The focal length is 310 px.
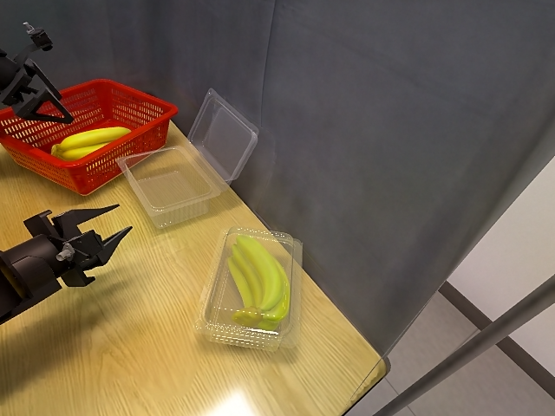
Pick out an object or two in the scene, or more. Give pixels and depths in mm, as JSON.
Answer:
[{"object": "red plastic basket", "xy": [75, 171], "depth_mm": 614}, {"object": "clear plastic clamshell container", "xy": [247, 273], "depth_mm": 488}]

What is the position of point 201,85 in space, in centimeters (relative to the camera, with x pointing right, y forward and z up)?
(-19.3, 79.7, 31.3)

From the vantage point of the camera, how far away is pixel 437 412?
118.0 cm

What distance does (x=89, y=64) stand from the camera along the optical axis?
2.828 ft

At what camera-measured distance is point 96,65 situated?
0.872m

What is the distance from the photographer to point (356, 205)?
51.1 cm

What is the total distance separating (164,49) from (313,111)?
1.961 ft

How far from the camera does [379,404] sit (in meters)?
1.167

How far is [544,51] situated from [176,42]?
0.803 meters

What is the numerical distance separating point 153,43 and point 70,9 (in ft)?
0.672

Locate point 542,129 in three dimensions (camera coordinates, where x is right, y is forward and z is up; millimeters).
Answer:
(233, 275, 69)

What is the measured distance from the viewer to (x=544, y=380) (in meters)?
1.309

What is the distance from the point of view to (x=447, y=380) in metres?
1.277

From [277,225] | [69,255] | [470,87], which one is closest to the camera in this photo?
[69,255]

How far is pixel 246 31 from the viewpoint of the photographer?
1.976 ft

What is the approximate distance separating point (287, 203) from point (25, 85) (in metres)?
0.517

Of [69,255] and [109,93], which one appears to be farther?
[109,93]

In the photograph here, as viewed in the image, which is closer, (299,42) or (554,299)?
(554,299)
